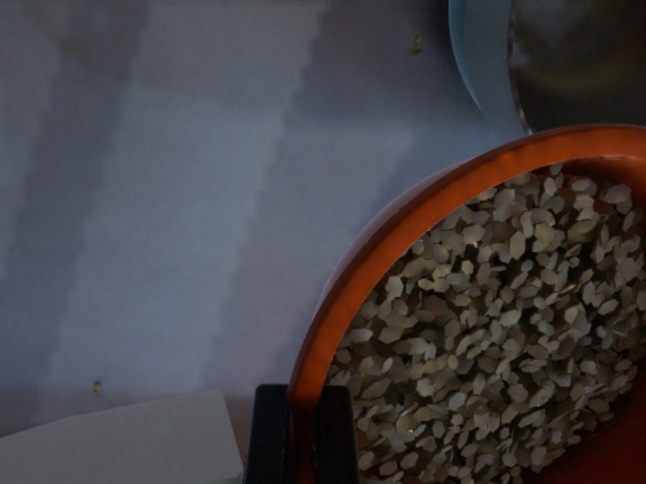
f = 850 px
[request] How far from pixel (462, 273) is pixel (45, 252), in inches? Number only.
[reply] 5.9
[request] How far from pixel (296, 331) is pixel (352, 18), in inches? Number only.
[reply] 4.5
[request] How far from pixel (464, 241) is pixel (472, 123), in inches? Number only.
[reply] 5.3
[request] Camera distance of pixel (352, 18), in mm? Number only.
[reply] 279
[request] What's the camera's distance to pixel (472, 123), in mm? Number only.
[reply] 308
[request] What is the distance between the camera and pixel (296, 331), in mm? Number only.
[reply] 318
